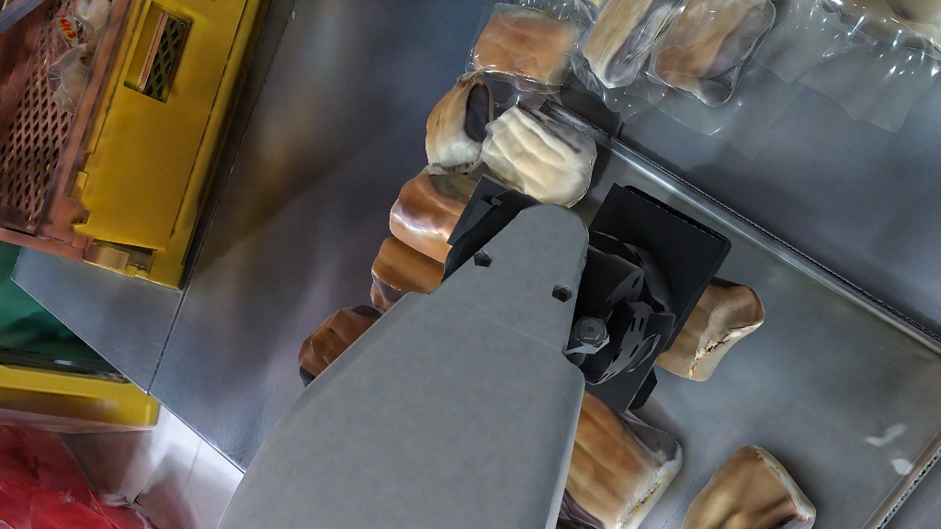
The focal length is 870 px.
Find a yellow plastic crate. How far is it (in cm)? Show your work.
Pixel: (143, 169)
Edge pixels: (96, 105), (224, 146)
Apparent size = √((224 - 96)² + (146 - 105)²) = 134 px
Actual size ≈ 17.7 cm
Depth = focal length · actual size / apparent size = 870 · 17.7 / 134 = 114.9 cm
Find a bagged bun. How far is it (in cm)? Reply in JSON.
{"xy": [603, 73], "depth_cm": 69.2}
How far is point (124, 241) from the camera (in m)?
1.093
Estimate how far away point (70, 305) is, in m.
1.397
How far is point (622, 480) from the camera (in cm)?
59.9
